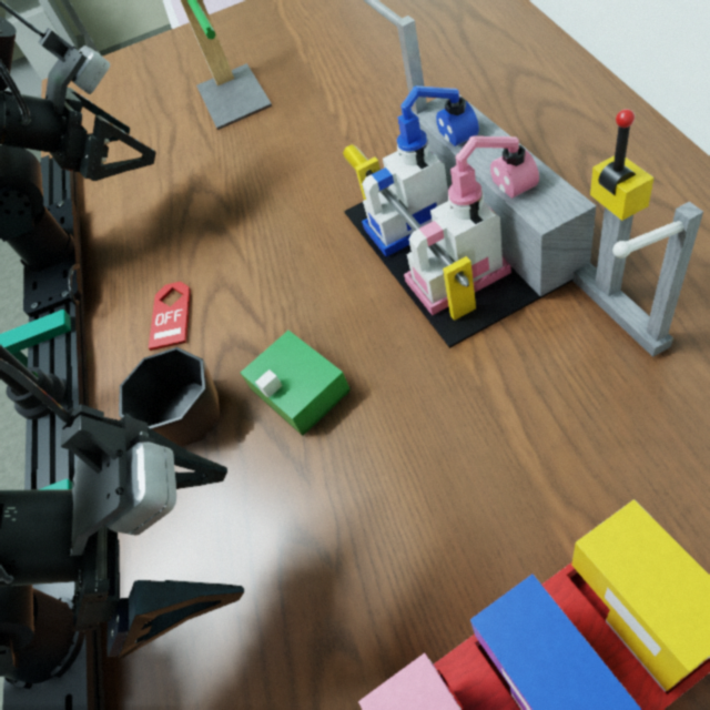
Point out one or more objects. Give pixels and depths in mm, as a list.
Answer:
- yellow box (641, 609): 353 mm
- tag (176, 316): 740 mm
- blue box (545, 679): 344 mm

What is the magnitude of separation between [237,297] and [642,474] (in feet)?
1.522

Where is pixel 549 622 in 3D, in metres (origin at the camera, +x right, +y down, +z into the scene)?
(0.110, 0.151, 0.359)

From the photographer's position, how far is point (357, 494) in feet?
1.865

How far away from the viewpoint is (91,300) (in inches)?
31.43

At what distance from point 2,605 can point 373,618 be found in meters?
0.264

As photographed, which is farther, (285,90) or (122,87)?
(122,87)

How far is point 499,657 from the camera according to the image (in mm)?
355

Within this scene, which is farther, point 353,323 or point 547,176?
point 353,323

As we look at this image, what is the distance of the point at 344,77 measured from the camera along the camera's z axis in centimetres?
96.2

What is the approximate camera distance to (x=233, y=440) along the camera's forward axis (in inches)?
24.82

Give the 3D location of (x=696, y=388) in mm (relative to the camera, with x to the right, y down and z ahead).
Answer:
(298, 30, 555)

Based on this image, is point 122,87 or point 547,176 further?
point 122,87

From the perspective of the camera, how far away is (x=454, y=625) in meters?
0.489

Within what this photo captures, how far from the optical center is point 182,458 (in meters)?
0.453

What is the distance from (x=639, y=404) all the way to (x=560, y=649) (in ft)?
0.903

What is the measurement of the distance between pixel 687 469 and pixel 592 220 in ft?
0.776

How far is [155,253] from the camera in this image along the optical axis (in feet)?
2.698
